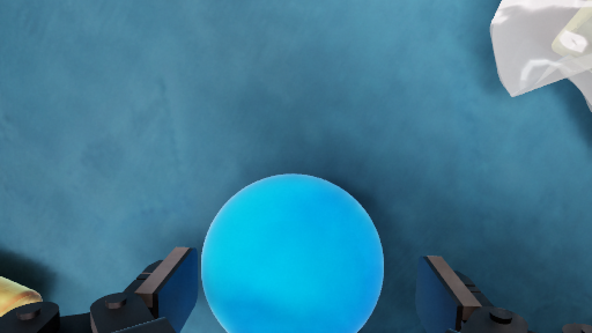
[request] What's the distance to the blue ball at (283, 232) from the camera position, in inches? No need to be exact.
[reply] 5 in
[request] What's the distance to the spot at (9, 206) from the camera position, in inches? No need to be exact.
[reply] 7 in
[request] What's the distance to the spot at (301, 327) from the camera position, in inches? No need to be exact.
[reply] 4 in
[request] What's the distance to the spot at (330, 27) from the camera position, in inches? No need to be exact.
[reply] 6 in
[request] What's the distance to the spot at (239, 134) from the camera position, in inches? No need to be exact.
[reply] 7 in
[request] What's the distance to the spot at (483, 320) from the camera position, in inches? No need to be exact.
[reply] 4 in
